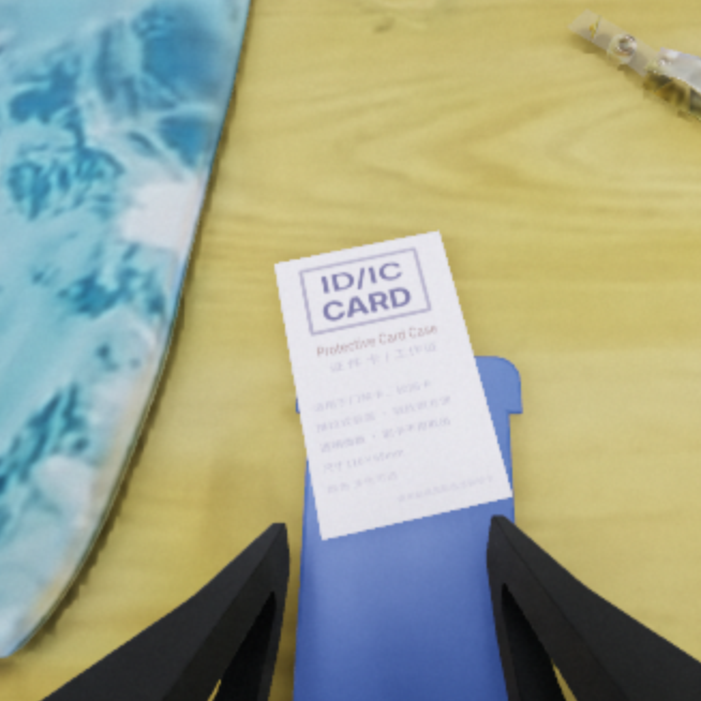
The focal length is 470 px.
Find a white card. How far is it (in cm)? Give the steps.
Pixel: (341, 309)
Edge pixels: (355, 247), (417, 518)
Span in pixels = sqrt((417 - 355)**2 + (518 - 247)**2) = 278 px
Physical span ~ 8.5 cm
Distance = focal length * physical span / span in pixels = 470 * 8.5 / 278 = 14.4 cm
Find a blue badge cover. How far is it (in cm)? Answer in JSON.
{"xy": [410, 594], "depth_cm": 12.7}
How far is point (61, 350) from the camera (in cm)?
13.8
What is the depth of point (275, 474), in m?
0.14
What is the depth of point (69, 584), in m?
0.13
